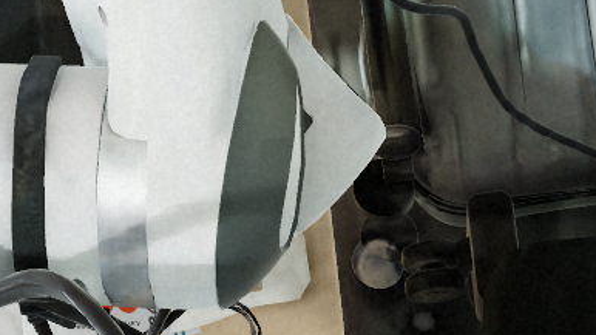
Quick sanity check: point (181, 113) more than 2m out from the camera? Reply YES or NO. NO
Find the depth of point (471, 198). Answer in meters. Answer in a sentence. Seen from the camera, point (471, 198) lies at a depth of 1.89m.
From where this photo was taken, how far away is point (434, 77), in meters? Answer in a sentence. In this image, the depth of point (434, 77) is roughly 1.88m.
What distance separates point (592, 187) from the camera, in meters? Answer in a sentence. Relative to the camera, point (592, 187) sits at a depth of 1.91m.
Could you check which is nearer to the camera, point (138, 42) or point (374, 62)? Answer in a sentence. Between point (138, 42) and point (374, 62), the one more in the foreground is point (138, 42).
